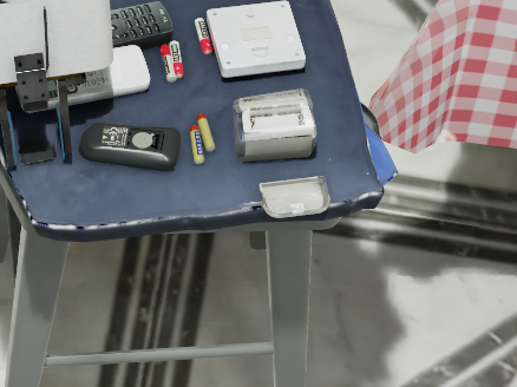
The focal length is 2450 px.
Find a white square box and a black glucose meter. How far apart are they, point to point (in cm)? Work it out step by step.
White square box: at (235, 31), depth ~ 244.4 cm
Black glucose meter: at (163, 149), depth ~ 235.7 cm
Gap across the image ~ 13.8 cm
Depth gap = 244.4 - 235.7 = 8.7 cm
Straight-line distance = sqrt(gap across the image**2 + depth gap**2) = sqrt(13.8**2 + 8.7**2) = 16.3 cm
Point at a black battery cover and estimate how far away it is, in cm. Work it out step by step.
Position in the image: (36, 150)
Edges: (22, 155), (55, 149)
Size in pixels = sqrt((55 - 22)**2 + (155 - 149)**2) = 34 px
Real size ~ 3.3 cm
Depth = focal length * real size / size in pixels = 2450 * 3.3 / 34 = 237.8 cm
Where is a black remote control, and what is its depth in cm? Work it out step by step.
Position in the image: (131, 27)
Edges: (136, 6), (145, 49)
Size in pixels = sqrt((145 - 136)**2 + (49 - 6)**2) = 44 px
Real size ~ 4.6 cm
Depth = focal length * real size / size in pixels = 2450 * 4.6 / 44 = 256.1 cm
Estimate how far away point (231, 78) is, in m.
2.44
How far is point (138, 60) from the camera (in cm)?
242.5
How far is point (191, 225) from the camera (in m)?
2.35
